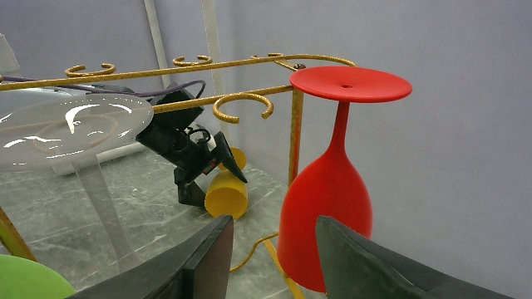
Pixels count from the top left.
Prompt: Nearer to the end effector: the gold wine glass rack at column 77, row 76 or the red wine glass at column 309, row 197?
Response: the red wine glass

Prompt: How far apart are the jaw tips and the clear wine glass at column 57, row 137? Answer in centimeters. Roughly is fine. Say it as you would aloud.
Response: nine centimetres

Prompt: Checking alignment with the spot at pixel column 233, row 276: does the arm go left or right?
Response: left

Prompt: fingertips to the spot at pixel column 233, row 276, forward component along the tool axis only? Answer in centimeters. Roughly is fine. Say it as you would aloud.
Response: thirteen centimetres

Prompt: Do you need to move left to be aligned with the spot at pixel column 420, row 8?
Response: no

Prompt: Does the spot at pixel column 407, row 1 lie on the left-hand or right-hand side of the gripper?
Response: right

